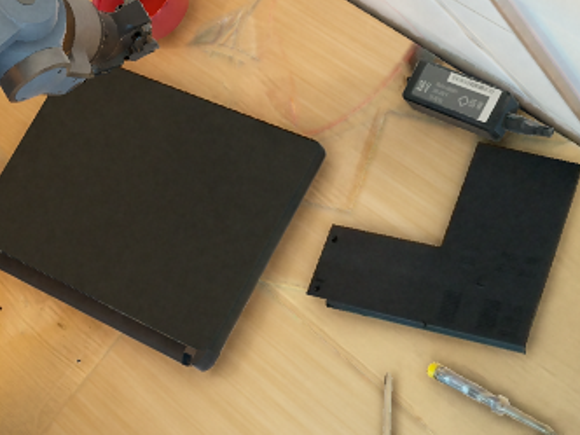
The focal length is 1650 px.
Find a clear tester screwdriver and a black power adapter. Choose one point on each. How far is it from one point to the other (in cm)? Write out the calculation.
Clear tester screwdriver: pixel (463, 386), depth ≈ 138.7 cm
Black power adapter: pixel (437, 96), depth ≈ 150.6 cm
Gap in the image plane ≈ 24.4 cm
Depth gap = 150.6 − 138.7 = 11.9 cm
Total distance = √(gap in the image plane² + depth gap²) = √(24.4² + 11.9²) = 27.1 cm
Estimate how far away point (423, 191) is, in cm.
150.3
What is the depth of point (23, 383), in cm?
163.2
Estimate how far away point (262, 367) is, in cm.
150.6
